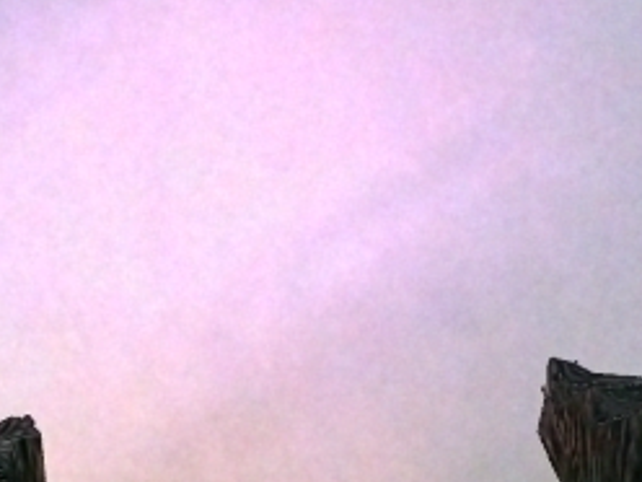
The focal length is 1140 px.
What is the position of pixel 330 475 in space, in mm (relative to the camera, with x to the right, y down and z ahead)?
(3, 69, 337)

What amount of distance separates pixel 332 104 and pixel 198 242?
0.063 meters

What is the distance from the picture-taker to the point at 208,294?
37.3 cm

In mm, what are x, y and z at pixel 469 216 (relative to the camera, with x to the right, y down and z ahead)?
(44, -7, 343)

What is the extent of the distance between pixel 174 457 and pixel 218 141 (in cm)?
10.8

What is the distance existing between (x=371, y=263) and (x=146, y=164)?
9.7 cm

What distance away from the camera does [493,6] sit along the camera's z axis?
1.184ft

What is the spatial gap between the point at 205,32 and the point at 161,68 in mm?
21

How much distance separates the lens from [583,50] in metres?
0.344

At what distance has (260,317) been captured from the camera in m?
0.363

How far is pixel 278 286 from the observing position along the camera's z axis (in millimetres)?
363

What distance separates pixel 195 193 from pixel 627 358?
0.153 metres

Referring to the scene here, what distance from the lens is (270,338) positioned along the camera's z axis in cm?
35.9

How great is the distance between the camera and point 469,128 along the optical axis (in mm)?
352

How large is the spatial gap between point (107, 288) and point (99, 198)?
3.5cm

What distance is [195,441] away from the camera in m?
0.359

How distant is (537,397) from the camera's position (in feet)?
1.045

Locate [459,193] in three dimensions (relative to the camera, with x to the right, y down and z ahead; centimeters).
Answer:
(4.1, -1.4, 34.7)
